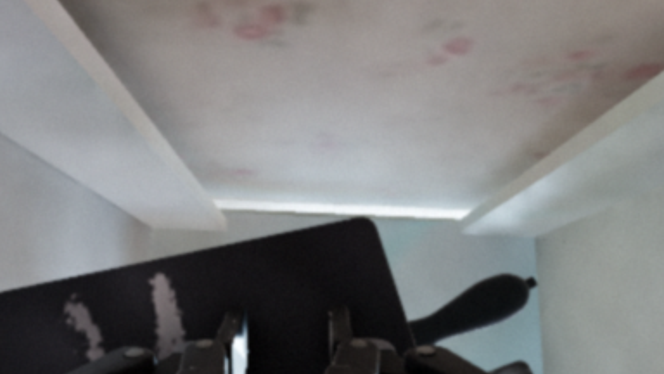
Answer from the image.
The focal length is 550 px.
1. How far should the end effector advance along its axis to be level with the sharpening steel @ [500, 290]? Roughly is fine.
About 0.11 m.
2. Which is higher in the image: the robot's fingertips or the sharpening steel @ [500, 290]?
The sharpening steel @ [500, 290].
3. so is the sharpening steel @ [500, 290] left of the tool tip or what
No
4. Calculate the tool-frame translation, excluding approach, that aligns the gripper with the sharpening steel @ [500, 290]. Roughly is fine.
Right by 0.12 m / down by 0.02 m.
